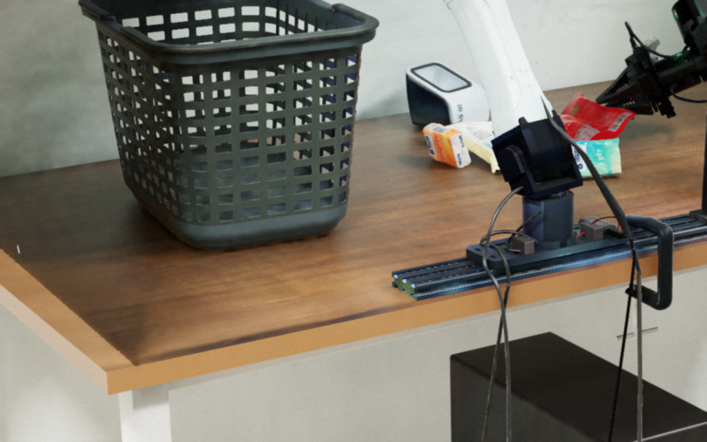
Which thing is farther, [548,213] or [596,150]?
[596,150]

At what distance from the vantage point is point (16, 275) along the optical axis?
234.0 centimetres

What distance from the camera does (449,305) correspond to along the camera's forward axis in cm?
221.0

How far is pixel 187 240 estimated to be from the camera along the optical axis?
94.67 inches

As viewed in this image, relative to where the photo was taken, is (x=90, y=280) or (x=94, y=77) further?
(x=94, y=77)

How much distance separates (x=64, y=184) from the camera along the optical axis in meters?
2.73

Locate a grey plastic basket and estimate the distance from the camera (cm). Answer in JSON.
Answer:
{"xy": [235, 199], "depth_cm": 236.0}

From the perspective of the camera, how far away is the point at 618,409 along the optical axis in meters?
2.70

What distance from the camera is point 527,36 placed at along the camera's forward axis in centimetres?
314.7

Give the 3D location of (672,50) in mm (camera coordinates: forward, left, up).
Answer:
(3295, -551, 294)

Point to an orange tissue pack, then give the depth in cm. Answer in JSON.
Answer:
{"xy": [450, 141], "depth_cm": 272.4}

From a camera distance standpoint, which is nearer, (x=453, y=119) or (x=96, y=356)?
(x=96, y=356)

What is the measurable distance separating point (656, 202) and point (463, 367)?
479 mm

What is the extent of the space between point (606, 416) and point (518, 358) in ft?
0.84

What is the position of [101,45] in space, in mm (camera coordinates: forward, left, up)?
(2573, 341, 237)

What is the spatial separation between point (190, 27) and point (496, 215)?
650 millimetres

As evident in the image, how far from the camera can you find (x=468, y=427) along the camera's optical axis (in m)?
2.91

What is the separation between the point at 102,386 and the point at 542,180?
0.60 meters

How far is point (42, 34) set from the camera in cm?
275.1
